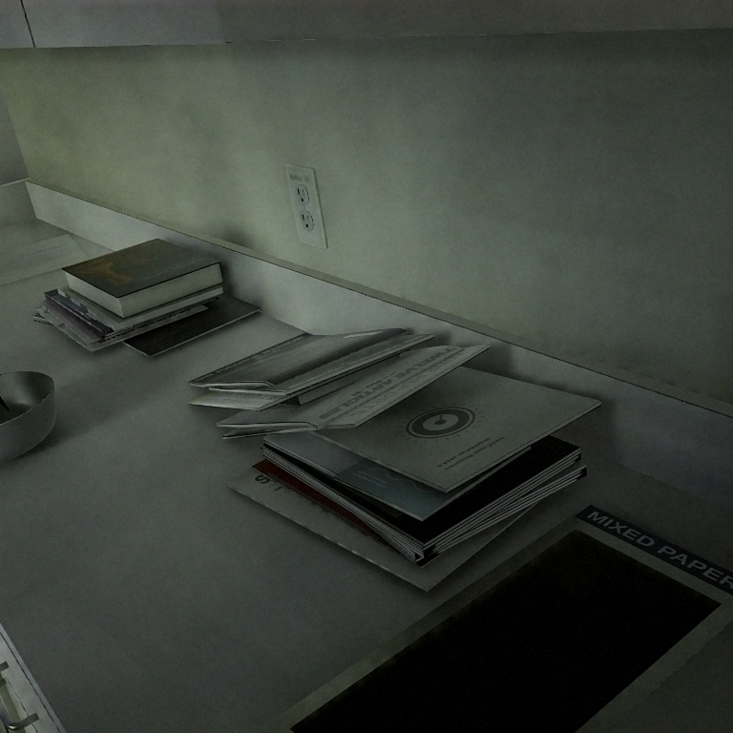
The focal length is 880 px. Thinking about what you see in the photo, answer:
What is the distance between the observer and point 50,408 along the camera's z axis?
1.136 meters

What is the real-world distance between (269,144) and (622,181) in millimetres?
627

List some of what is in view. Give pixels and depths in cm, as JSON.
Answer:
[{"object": "thin book", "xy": [169, 307], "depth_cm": 144.7}, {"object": "purple magazine", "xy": [71, 314], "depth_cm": 150.6}]

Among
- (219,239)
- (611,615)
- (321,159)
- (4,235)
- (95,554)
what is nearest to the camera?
(611,615)

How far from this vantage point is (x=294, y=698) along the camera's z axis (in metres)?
0.699

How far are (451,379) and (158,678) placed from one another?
464 millimetres

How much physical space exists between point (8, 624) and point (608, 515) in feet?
1.914

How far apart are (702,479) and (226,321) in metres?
0.832

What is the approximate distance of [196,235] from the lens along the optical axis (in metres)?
1.584

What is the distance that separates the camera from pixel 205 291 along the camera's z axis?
148.5 cm

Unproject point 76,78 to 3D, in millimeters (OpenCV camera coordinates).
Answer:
(-592, -589, 1793)

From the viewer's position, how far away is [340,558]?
849 millimetres

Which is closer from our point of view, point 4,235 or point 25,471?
point 25,471

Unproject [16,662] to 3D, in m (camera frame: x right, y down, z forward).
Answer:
(-0.344, 0.292, 0.863)

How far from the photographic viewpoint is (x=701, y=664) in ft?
2.196

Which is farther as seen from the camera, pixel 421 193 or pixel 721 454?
pixel 421 193

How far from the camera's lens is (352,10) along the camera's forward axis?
1.689 ft

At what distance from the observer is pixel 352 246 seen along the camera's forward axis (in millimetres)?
1211
